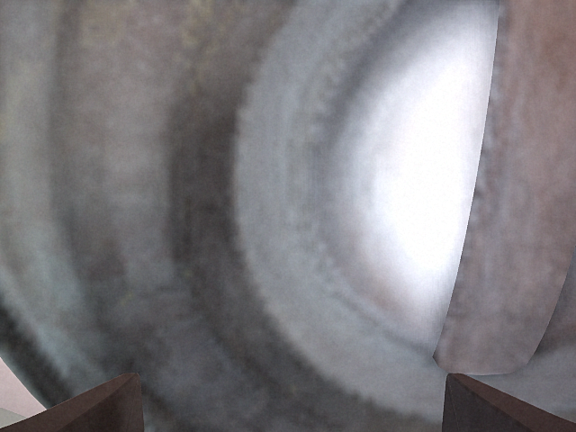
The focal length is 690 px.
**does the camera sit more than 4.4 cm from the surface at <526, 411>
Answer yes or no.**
yes

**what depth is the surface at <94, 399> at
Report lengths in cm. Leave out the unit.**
10.0

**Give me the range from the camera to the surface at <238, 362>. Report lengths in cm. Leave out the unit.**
18.9

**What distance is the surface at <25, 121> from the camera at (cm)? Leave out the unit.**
17.0

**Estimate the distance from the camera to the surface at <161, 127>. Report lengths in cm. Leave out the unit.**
16.2

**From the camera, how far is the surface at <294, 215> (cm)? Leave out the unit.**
17.6

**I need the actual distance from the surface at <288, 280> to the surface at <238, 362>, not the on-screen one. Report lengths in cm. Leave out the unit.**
2.8

